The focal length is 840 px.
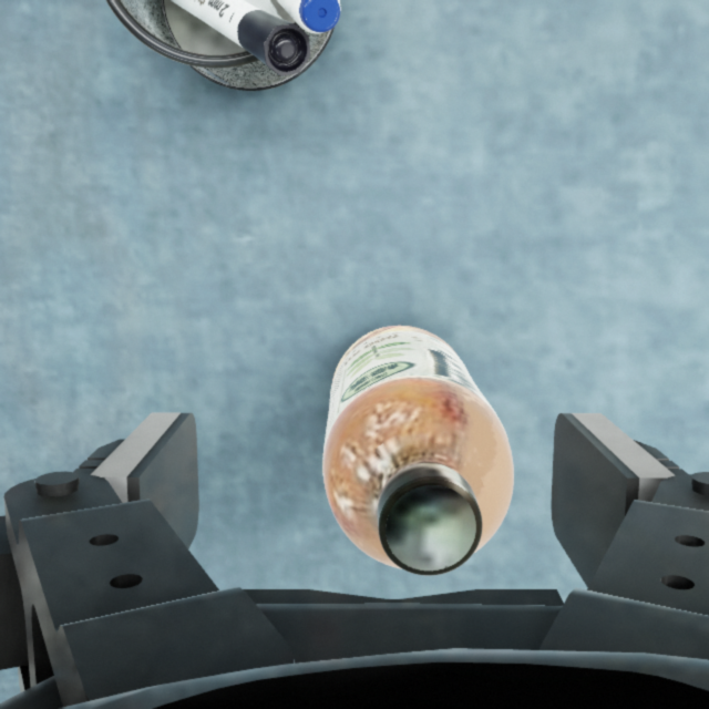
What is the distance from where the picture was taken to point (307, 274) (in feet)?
1.344

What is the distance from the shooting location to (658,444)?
1.392 feet

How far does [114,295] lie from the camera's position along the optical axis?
0.412 metres

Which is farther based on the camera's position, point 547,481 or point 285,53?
point 547,481

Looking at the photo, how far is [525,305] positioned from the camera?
0.412 m

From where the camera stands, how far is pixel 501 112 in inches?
15.58

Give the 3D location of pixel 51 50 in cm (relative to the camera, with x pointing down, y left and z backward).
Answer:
(-14.3, 14.2, -39.1)

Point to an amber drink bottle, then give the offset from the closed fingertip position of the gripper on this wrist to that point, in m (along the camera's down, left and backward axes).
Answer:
(414,393), offset (-0.008, -0.016, -0.124)

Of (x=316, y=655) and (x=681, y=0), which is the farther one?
(x=681, y=0)

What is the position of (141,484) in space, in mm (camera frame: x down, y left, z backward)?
(17, 28, -109)

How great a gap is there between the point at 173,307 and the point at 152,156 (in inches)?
2.87

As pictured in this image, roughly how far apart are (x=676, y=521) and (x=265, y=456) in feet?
1.177

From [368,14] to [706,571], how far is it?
367mm

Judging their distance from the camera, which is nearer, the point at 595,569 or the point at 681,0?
the point at 595,569

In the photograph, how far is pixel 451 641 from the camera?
6.8cm

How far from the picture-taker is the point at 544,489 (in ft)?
1.406

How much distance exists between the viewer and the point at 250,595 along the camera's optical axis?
78 millimetres

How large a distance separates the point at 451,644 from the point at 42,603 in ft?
0.106
